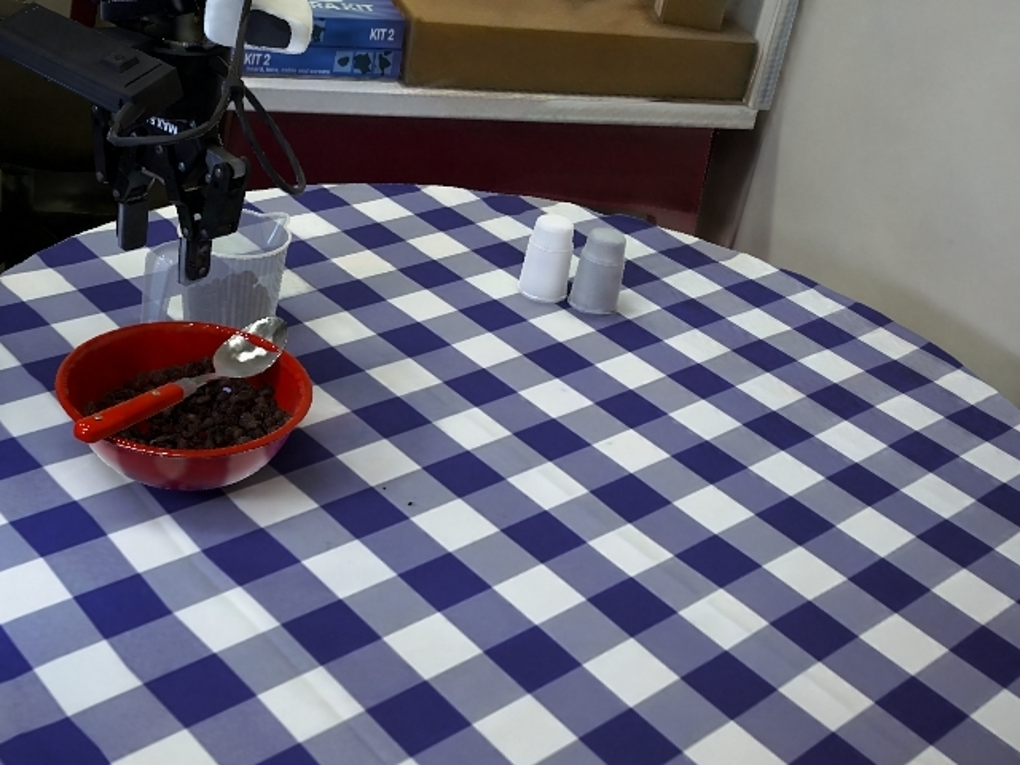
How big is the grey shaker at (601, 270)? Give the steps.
True size ≈ 7.7 cm
Endpoints: (589, 315), (614, 229)
Size in the image = √((614 − 589)² + (315 − 229)²) = 90 px
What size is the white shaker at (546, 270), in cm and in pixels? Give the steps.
True size ≈ 7.6 cm
Endpoints: (539, 301), (560, 215)
Size in the image = √((560 − 539)² + (301 − 215)²) = 89 px
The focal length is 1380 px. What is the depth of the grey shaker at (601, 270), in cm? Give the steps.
Distance from the camera = focal length × true size / size in the image = 1380 × 7.7 / 90 = 118.1 cm
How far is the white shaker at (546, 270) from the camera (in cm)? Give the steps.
Distance from the camera = focal length × true size / size in the image = 1380 × 7.6 / 89 = 117.8 cm
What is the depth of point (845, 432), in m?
1.10
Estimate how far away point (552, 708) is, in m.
0.78
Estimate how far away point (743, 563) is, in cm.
92.9
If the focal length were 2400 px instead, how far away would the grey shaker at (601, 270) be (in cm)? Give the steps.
Distance from the camera = focal length × true size / size in the image = 2400 × 7.7 / 90 = 205.3 cm
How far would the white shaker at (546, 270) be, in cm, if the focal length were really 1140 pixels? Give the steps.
Distance from the camera = focal length × true size / size in the image = 1140 × 7.6 / 89 = 97.3 cm
